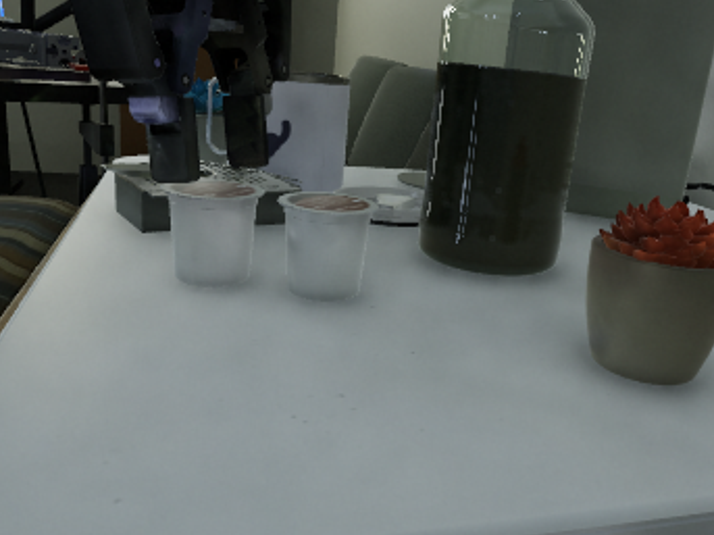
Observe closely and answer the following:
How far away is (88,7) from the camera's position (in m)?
0.274

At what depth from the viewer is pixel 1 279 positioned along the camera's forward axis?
0.511m

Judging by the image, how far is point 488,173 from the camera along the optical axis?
1.257 ft

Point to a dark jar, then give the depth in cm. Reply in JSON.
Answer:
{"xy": [498, 121], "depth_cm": 37.4}

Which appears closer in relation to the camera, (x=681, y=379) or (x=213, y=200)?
(x=681, y=379)

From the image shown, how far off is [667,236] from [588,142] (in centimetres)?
34.7

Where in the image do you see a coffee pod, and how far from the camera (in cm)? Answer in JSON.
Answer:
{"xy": [219, 234], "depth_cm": 33.9}

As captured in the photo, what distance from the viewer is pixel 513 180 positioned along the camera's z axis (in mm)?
382

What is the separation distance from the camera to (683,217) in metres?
0.262

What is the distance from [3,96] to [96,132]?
0.352ft

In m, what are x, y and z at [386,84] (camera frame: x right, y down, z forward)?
(0.089, -0.516, 1.932)

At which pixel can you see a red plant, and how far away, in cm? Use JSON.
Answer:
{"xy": [687, 282], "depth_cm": 24.9}

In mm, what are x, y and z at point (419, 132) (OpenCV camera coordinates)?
(149, -312, 1574)

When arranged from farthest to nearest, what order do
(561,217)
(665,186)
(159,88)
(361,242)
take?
(665,186) > (561,217) > (361,242) > (159,88)

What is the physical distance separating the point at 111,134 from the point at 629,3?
0.620 metres

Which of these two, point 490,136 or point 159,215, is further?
point 159,215

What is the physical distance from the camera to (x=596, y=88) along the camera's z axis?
56.5 cm

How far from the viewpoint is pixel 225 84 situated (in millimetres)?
367

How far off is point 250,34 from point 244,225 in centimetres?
9.4

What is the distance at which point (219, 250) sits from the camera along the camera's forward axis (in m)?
0.342
